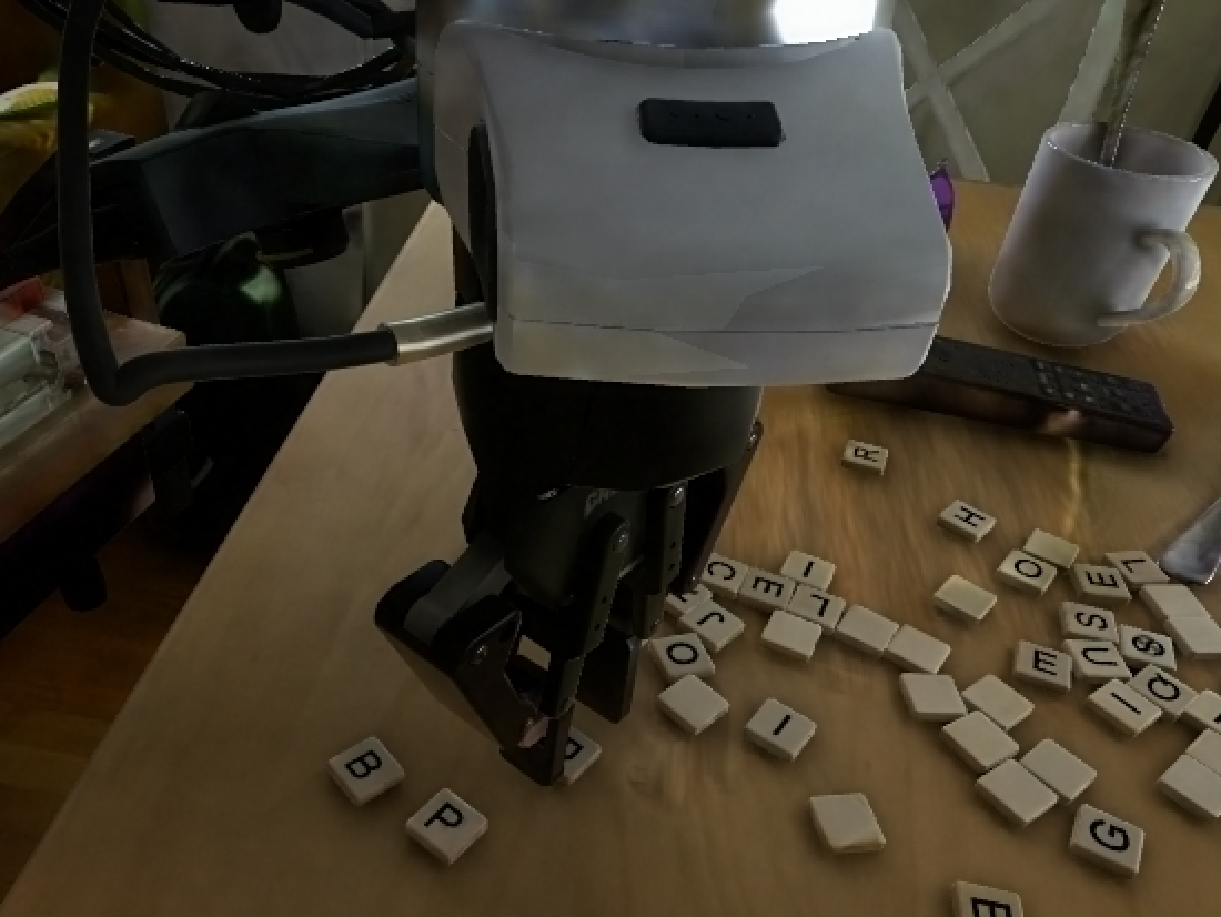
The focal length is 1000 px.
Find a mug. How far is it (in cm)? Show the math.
Pixel: (1135, 207)
Endpoints: (1077, 346), (1132, 127)
Size in the image = sqrt((1132 - 1077)^2 + (346 - 127)^2) = 226 px
True size: about 12.2 cm
Distance from the camera = focal length * true size / size in the image = 1000 * 12.2 / 226 = 54.0 cm
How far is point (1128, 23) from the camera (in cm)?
53.9
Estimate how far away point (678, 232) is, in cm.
13.4
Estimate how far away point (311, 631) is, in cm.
37.5
